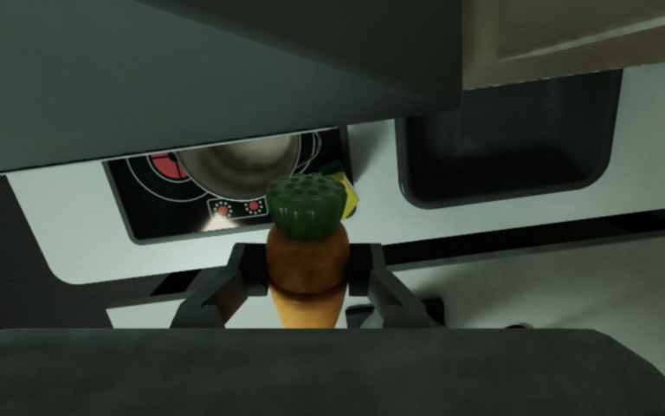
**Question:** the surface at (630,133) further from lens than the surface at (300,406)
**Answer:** yes

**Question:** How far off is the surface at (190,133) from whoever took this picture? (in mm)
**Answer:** 63mm

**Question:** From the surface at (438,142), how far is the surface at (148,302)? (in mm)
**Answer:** 544mm

